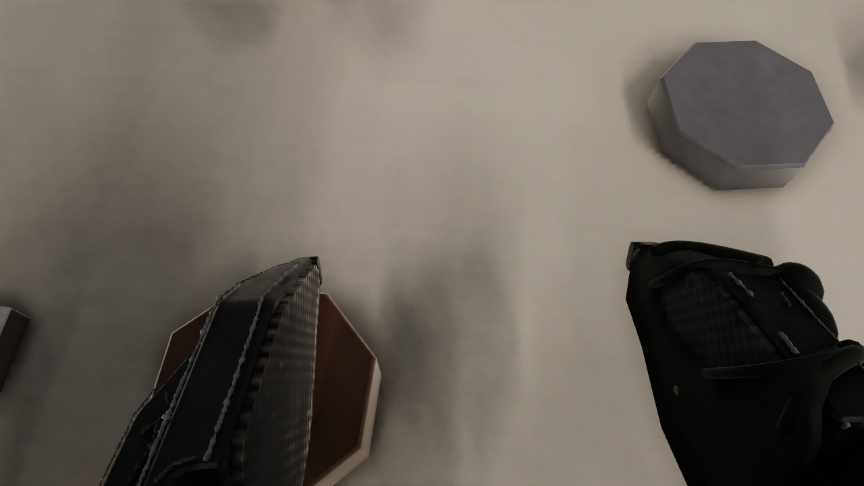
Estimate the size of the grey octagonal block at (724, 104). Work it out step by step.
Physical size ≈ 4.4 cm
Opposite edges: (669, 68), (809, 160)
Size in the image = √((809 - 669)² + (160 - 68)²) = 168 px
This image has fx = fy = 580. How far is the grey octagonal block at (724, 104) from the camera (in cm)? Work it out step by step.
Depth = focal length · physical size / size in the image = 580 · 4.4 / 168 = 15.2 cm
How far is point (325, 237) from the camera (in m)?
0.153
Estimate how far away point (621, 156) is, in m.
0.165
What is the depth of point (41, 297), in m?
0.145
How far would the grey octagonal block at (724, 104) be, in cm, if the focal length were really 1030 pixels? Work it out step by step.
Depth = focal length · physical size / size in the image = 1030 · 4.4 / 168 = 27.0 cm
